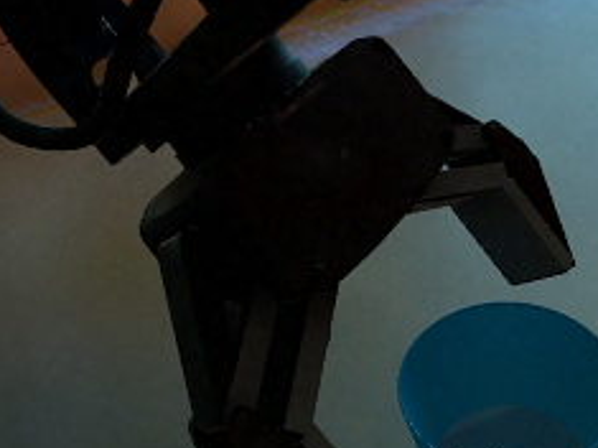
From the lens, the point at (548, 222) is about 299 mm away.
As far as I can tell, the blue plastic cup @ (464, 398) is 373 mm from the camera.
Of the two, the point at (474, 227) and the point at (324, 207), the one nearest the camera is the point at (324, 207).
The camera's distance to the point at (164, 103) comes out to 243 mm.
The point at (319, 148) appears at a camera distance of 240 mm.
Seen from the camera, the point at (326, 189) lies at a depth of 238 mm.
